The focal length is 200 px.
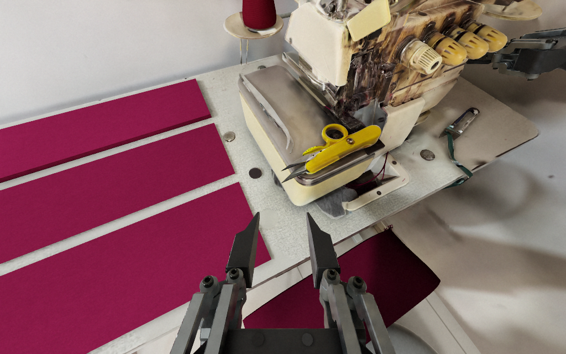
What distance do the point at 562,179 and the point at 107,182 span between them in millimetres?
816

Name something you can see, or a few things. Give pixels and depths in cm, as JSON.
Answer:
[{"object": "magenta fabric band", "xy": [107, 191], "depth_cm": 28.5}, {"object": "yellow thread snips", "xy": [328, 154], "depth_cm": 19.8}, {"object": "pale yellow cover", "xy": [380, 10], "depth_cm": 13.0}]

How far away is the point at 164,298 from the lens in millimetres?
218

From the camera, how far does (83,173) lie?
0.301m

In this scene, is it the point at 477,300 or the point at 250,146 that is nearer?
the point at 250,146

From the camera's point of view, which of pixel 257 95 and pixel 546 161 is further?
pixel 546 161

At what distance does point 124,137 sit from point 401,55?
0.408m

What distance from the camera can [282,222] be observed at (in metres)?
0.266

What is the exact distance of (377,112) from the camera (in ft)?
0.836

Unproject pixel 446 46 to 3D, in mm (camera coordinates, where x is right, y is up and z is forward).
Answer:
(150, 119, 181)

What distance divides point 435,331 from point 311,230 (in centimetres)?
101.1

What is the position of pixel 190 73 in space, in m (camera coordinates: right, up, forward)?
(-0.227, 0.254, 0.484)

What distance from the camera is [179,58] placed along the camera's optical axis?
0.450 metres

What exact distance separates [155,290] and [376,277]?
35.3cm

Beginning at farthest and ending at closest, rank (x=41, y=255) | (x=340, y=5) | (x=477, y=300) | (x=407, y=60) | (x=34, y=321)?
(x=477, y=300), (x=41, y=255), (x=34, y=321), (x=407, y=60), (x=340, y=5)

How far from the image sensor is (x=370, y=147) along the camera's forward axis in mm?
221

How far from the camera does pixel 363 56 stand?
0.639 ft

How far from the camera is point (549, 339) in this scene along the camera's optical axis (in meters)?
0.511
